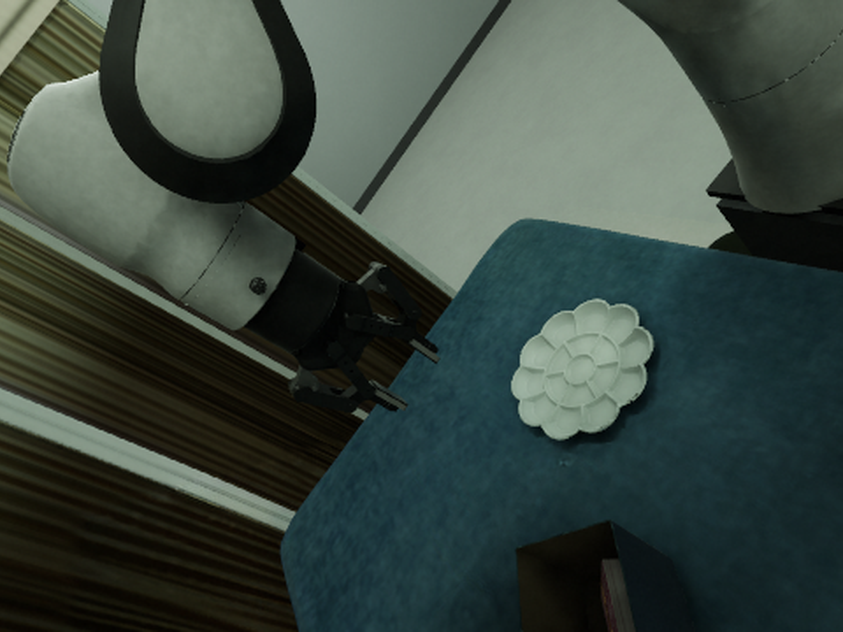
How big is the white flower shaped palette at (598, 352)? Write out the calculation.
True size ≈ 17.6 cm
Opposite edges: (527, 424), (637, 314)
Size in pixels = √((637 − 527)² + (424 − 314)²) = 156 px
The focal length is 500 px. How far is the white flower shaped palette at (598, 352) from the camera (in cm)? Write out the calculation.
Distance from the camera = focal length × true size ÷ size in pixels = 500 × 17.6 ÷ 156 = 56.4 cm
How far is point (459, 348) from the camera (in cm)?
78.9
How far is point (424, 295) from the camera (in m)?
1.61
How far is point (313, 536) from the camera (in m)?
0.82
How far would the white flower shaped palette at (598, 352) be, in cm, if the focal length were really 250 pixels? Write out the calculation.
Distance from the camera = focal length × true size ÷ size in pixels = 250 × 17.6 ÷ 156 = 28.2 cm
